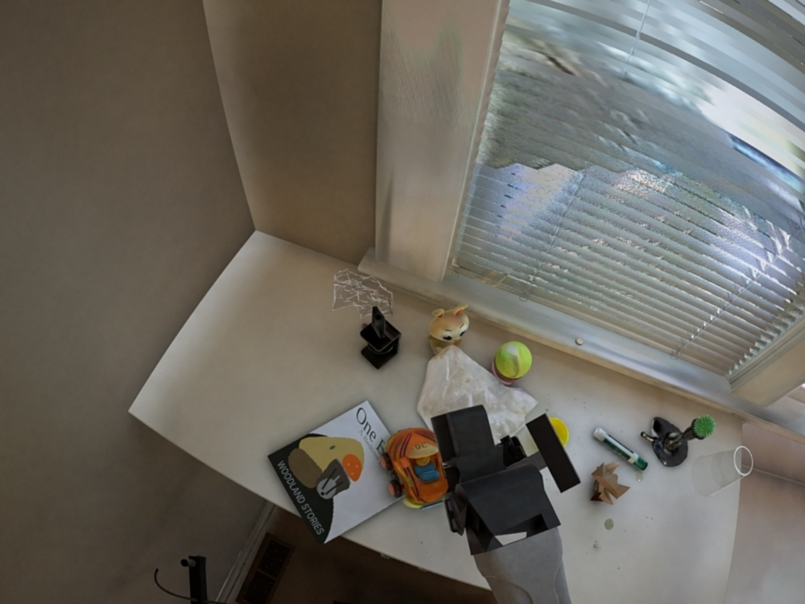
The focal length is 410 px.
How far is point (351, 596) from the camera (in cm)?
129.0
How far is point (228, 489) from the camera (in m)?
1.083
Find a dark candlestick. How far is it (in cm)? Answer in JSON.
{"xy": [665, 448], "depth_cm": 61.3}
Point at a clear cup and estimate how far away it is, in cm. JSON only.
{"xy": [729, 469], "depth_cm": 50.8}
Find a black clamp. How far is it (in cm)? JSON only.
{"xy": [375, 353], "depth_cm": 70.3}
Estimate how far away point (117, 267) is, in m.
0.504
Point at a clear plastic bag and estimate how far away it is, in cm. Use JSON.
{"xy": [368, 289], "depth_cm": 66.8}
